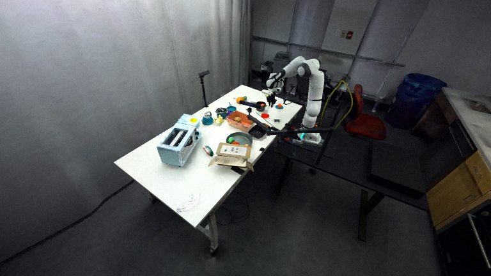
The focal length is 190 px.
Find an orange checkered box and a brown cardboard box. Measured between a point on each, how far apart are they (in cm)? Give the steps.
Orange checkered box: pixel (246, 124), depth ≈ 203.4 cm
Brown cardboard box: pixel (231, 154), depth ≈ 153.2 cm
Offset in the image plane ≈ 30.6 cm
Depth offset = 203.4 − 153.2 = 50.2 cm
Total distance = √(offset in the image plane² + depth offset²) = √(30.6² + 50.2²) = 58.8 cm
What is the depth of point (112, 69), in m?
1.678
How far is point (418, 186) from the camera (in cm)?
143.1
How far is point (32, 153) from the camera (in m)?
1.406
